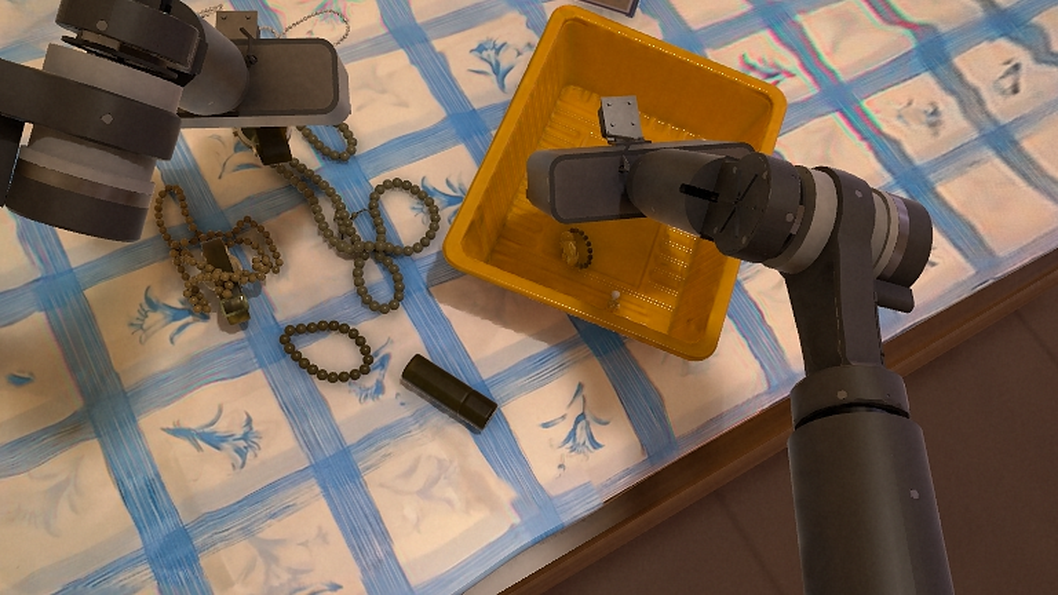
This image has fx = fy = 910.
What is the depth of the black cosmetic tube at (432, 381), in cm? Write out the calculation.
Actual span ~ 4.9 cm
Edge pixels: (407, 365), (463, 400)
Span in the image = sqrt((463 - 407)**2 + (400 - 365)**2) = 66 px
Depth = focal length * actual span / span in the image = 910 * 4.9 / 66 = 67.6 cm
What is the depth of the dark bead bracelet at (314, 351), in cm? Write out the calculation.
Actual span ~ 6.4 cm
Edge pixels: (283, 351), (370, 351)
Span in the image = 370 - 283 = 87 px
Depth = focal length * actual span / span in the image = 910 * 6.4 / 87 = 66.9 cm
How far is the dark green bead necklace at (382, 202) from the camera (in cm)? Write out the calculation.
Actual span ~ 8.5 cm
Edge pixels: (329, 239), (411, 183)
Span in the image = sqrt((411 - 329)**2 + (239 - 183)**2) = 99 px
Depth = focal length * actual span / span in the image = 910 * 8.5 / 99 = 78.1 cm
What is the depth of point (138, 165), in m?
0.398
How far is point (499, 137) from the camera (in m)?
0.722
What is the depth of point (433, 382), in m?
0.674
